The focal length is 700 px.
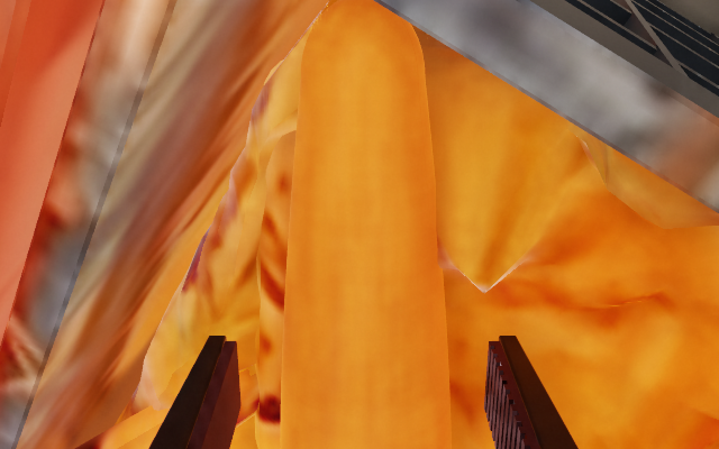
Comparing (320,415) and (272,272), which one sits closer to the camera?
(320,415)

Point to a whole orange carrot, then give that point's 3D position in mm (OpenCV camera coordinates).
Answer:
[367, 51], at (2, -40, 161)

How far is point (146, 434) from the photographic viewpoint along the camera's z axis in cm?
26.2

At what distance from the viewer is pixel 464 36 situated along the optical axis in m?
0.123

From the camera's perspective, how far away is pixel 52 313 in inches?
7.20

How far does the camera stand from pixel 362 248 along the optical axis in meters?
0.171

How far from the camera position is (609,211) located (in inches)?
6.80

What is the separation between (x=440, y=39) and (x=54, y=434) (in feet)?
0.694

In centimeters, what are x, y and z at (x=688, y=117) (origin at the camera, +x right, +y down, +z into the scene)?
(5.7, -1.9, 12.0)

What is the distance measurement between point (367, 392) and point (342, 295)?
27 mm

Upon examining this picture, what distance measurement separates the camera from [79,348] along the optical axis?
0.216 metres

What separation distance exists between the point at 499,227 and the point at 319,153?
1.84 inches

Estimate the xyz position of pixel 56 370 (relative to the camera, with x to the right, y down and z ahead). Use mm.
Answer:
(-90, 44, 208)

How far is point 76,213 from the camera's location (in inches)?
6.49

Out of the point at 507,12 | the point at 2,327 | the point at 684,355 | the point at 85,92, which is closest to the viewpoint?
the point at 507,12

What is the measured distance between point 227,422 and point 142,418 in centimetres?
10.9

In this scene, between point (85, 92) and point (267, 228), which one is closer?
point (85, 92)

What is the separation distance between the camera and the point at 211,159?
0.755 ft
